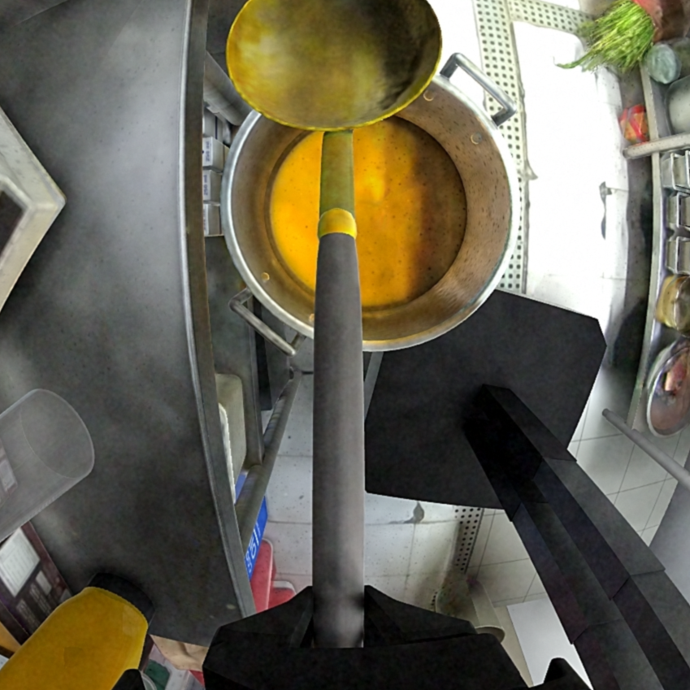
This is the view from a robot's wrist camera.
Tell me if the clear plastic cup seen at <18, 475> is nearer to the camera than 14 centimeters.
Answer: No.
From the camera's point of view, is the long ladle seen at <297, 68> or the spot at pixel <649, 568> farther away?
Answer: The spot at pixel <649, 568>.
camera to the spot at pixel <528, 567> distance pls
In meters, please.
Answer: 1.441 meters.
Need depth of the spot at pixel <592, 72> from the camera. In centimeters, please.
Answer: 86.5 centimeters.
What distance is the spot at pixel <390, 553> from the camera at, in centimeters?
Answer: 139.5 centimeters.
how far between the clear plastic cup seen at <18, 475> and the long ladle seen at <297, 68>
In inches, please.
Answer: 13.3 inches.
